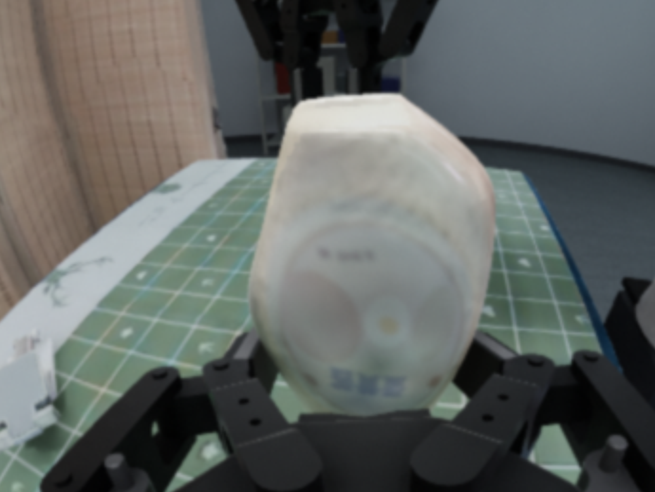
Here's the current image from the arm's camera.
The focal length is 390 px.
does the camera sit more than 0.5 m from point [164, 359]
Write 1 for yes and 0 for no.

0

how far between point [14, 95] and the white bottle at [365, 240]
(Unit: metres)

Best guess: 0.844 m.

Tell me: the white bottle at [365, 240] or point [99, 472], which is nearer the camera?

It's point [99, 472].

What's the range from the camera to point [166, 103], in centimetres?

Close to 81.6 cm.

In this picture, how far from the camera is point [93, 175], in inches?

35.4 in.

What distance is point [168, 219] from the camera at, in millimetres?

It's roughly 566 mm from the lens.

